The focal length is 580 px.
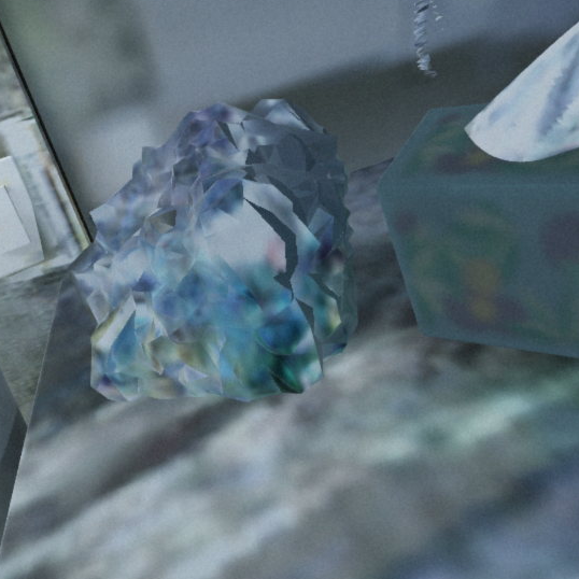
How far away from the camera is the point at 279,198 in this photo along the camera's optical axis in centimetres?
29.5

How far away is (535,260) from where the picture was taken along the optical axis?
0.307 m

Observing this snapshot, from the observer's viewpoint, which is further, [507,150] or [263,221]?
[507,150]

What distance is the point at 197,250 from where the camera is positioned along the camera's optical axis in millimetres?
290

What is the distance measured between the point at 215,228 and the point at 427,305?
140 mm

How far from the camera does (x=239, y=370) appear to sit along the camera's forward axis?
0.314 m

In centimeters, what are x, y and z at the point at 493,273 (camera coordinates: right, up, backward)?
(10.4, 1.1, -32.3)

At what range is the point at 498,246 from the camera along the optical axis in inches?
12.26

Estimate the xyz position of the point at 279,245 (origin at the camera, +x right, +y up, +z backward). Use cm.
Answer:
(-0.6, 2.3, -28.7)

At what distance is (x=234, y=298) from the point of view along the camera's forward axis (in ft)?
0.963

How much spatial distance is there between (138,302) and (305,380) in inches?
4.05

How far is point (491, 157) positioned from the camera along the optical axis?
315mm

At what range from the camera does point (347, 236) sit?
358 millimetres

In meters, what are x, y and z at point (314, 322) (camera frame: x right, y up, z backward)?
(0.012, -0.016, -0.322)

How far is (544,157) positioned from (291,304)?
14.5 centimetres

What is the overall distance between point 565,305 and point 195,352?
0.619 feet

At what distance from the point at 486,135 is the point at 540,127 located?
0.040 meters

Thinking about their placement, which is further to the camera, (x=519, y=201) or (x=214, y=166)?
(x=214, y=166)

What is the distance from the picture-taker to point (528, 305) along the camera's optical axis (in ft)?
1.064

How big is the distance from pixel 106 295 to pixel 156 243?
52 millimetres
